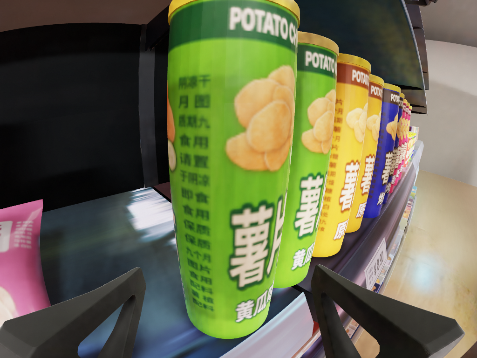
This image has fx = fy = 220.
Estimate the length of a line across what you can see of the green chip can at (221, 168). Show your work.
Physical size ≈ 6.1 cm
Edge pixels: (169, 166), (289, 171)
Size in pixels = √((289 − 169)² + (171 − 166)²) = 120 px
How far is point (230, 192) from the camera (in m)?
0.10
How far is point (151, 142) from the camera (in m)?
0.40
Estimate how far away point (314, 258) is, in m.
0.23
